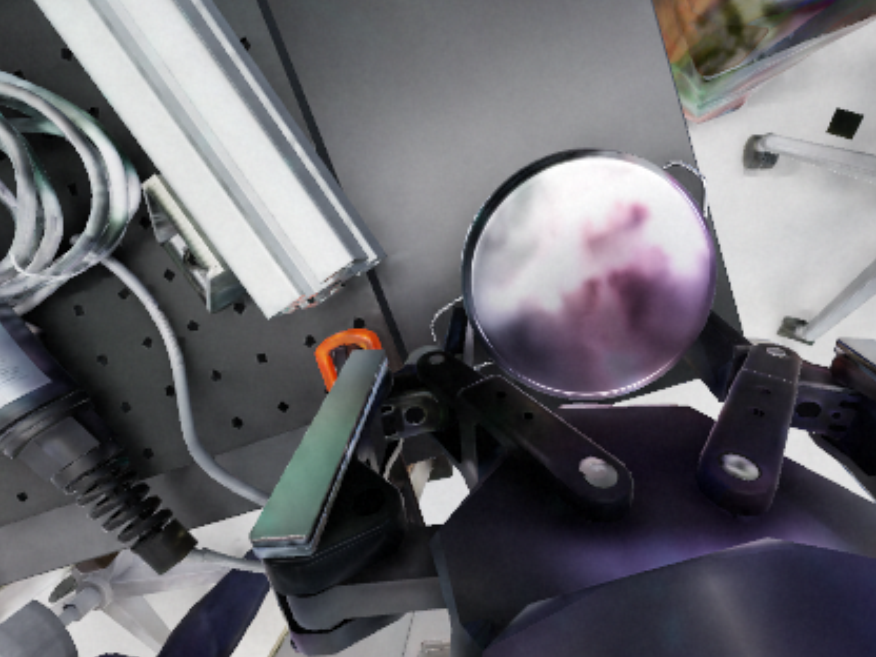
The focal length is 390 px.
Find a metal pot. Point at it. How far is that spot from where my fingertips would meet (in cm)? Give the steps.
Where the fingertips would meet: at (572, 313), depth ~ 16.9 cm
Metal pot: at (605, 276), depth ~ 12.8 cm
Forward = object depth - fingertip depth = 12.8 - 16.9 = -4.1 cm
Right of the fingertips ~ 0.3 cm
Down from the fingertips ~ -1.2 cm
Total distance = sqrt(forward**2 + right**2 + down**2) = sqrt((-4.1)**2 + 0.3**2 + (-1.2)**2) = 4.3 cm
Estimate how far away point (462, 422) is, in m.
0.098
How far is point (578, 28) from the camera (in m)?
0.169
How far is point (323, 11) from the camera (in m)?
0.174
